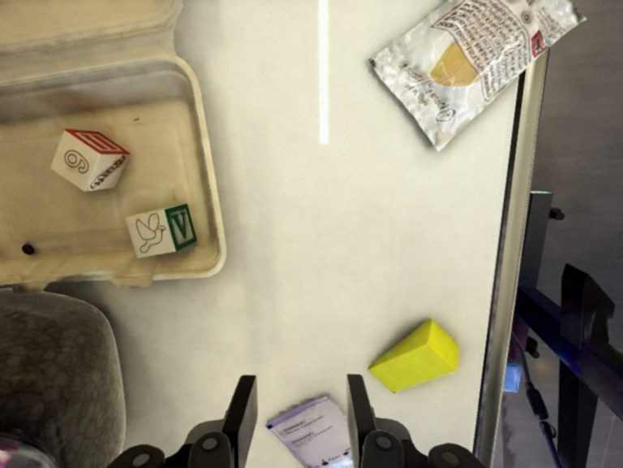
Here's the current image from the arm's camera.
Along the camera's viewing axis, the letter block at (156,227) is 217 millimetres out.
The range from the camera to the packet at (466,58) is 188 millimetres.
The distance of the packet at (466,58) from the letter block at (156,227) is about 223 millimetres.
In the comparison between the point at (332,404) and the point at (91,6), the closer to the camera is the point at (91,6).
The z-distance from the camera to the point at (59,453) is 204 millimetres.
